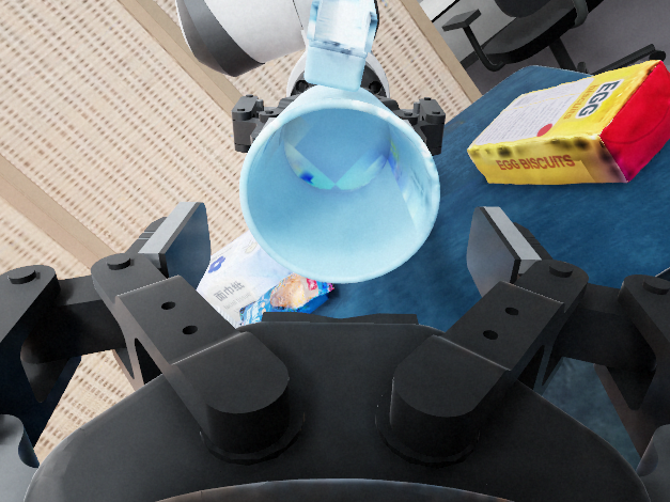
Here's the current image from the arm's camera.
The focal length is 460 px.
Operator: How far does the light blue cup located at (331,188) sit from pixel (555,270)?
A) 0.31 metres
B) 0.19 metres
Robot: B
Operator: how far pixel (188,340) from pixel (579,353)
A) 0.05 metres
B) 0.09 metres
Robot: B
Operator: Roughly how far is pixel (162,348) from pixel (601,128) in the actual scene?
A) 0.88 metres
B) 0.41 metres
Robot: B
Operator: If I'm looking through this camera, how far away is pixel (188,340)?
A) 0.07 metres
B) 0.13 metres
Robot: A
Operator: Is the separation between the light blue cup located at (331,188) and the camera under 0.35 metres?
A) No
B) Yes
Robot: B
